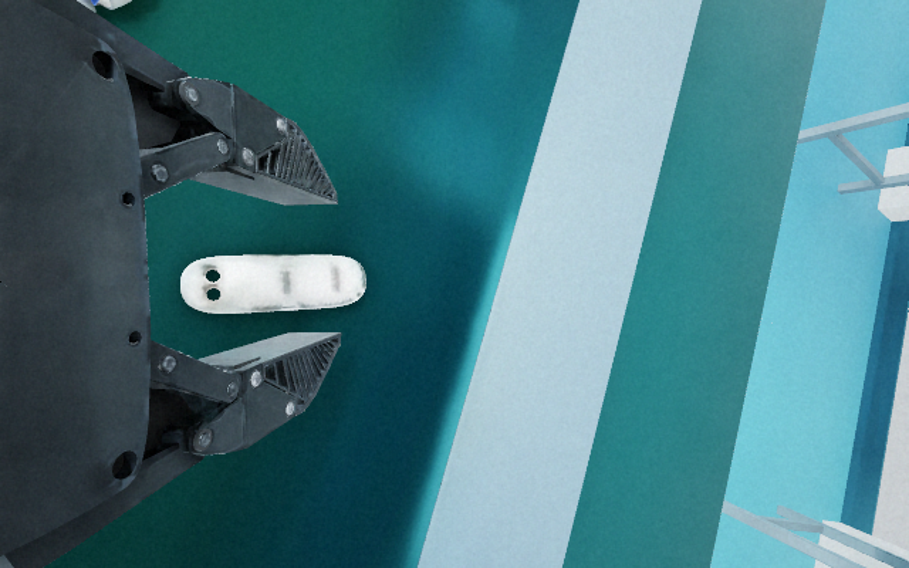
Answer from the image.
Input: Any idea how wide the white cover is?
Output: ~3.2 cm
